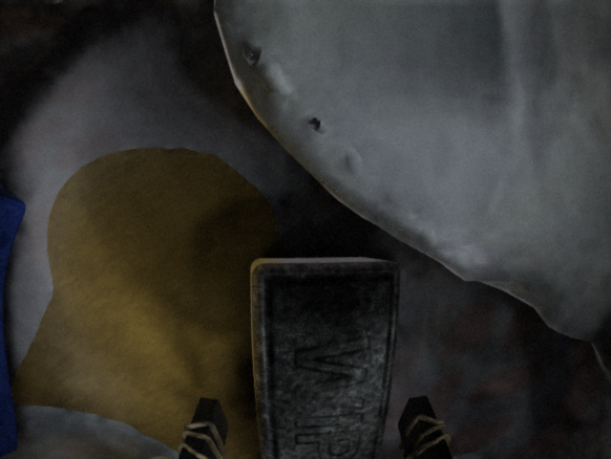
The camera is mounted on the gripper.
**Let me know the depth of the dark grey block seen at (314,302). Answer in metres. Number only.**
0.078

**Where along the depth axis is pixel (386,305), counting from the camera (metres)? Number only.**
0.083

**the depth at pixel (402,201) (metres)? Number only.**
0.036

